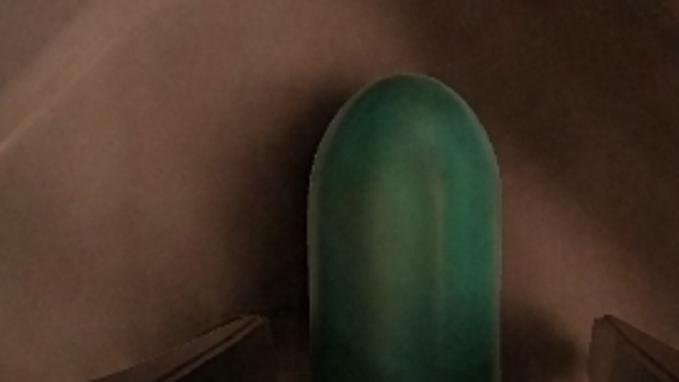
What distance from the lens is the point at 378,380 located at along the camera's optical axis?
0.383 feet

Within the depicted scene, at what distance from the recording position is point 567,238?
0.450 feet

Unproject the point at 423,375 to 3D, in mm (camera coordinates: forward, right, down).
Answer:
(116, 10, 23)

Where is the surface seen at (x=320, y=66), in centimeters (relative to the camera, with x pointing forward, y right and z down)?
(13.9, -0.2, -1.8)

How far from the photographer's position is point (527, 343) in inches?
5.49

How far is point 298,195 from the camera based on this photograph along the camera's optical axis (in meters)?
0.141

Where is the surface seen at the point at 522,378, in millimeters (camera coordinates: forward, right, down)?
(140, 27, 28)

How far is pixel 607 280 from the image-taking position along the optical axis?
137 mm

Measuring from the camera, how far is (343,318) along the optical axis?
11.9cm

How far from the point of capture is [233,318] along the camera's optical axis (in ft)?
0.475

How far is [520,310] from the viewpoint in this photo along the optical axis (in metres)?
0.139

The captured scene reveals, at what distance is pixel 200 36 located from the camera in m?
0.141
